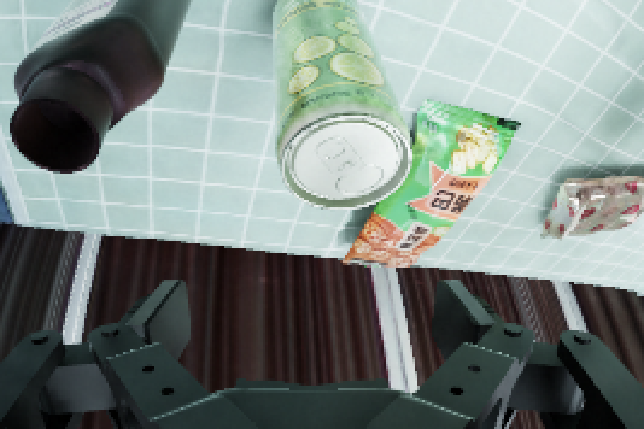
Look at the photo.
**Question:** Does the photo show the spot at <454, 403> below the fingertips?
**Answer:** Yes.

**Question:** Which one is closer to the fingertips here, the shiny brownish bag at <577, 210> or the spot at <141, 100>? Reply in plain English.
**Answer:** The closer one is the spot at <141, 100>.

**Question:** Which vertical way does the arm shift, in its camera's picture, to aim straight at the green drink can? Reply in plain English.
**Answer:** Up from the camera's view.

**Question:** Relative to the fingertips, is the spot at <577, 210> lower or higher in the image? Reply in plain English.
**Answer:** In the image, the spot at <577, 210> appears higher than the fingertips.

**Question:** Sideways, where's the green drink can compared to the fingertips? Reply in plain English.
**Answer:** Roughly 7 millimetres right for the green drink can.

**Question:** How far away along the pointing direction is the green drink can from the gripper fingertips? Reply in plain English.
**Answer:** About 33 millimetres along the axis.

